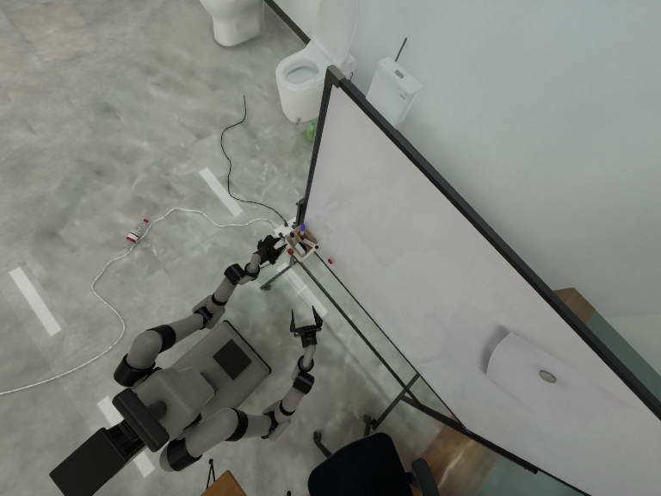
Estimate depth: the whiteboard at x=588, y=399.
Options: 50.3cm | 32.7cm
50.3cm
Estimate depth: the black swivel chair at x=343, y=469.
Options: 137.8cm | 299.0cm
137.8cm
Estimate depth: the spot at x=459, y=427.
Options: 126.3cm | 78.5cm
126.3cm
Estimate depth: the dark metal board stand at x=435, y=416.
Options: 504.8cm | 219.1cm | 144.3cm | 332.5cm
144.3cm
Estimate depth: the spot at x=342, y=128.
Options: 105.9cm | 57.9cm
57.9cm
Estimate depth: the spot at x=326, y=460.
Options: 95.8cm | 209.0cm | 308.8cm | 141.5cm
141.5cm
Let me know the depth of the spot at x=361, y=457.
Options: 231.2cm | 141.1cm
141.1cm
